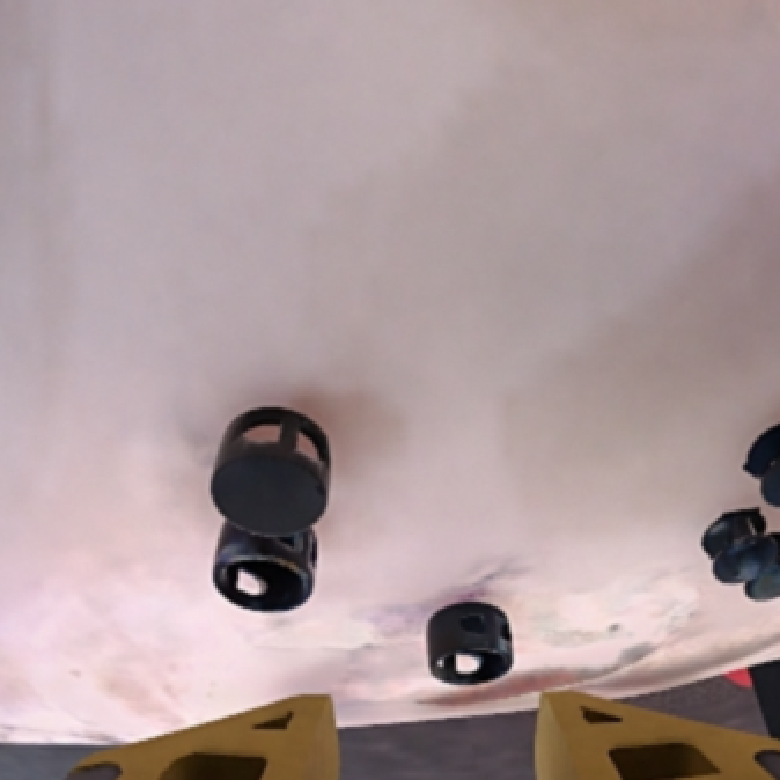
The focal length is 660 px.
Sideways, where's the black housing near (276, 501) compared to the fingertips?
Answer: Around 2.1 cm to the left.
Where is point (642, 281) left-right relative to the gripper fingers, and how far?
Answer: My estimate is 2.7 cm to the right.
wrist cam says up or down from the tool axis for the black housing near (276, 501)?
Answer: Up, in the camera frame.
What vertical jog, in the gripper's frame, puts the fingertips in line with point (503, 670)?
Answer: Go 1.6 cm down.
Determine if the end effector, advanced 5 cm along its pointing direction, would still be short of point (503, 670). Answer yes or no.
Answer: no
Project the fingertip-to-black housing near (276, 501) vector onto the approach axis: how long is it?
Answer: 0.9 cm more.
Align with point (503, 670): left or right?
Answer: Right, judging by the image.
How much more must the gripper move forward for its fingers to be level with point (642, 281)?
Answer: 1.2 cm ahead.
